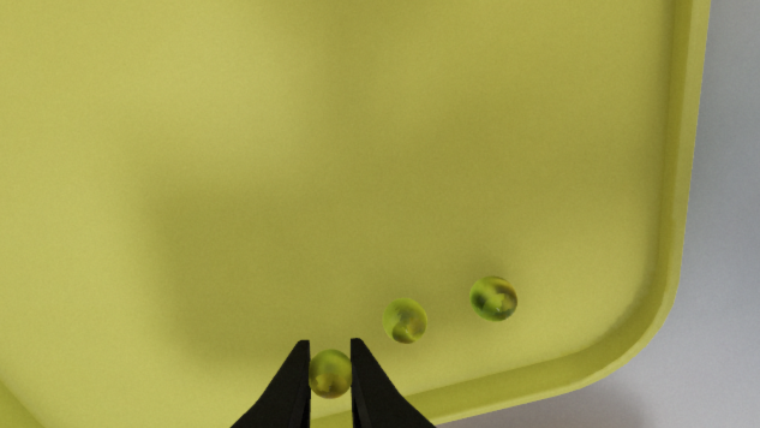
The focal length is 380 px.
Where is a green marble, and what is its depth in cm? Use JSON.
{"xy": [491, 291], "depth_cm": 10.5}
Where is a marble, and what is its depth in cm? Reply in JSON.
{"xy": [334, 364], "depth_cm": 10.1}
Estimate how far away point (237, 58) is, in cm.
8.7
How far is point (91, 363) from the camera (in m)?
0.121
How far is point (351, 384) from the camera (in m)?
0.104
